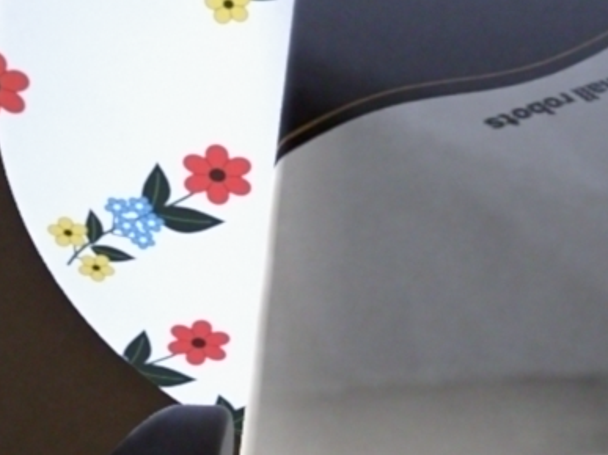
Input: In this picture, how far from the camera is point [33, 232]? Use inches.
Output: Around 4.0 in.
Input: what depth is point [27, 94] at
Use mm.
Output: Around 93 mm.
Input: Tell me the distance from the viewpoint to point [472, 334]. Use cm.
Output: Around 3.7 cm.
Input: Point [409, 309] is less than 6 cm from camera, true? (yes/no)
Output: Yes.
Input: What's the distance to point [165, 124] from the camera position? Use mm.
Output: Around 94 mm.
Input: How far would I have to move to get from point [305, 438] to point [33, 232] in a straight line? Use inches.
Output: Around 2.9 in.
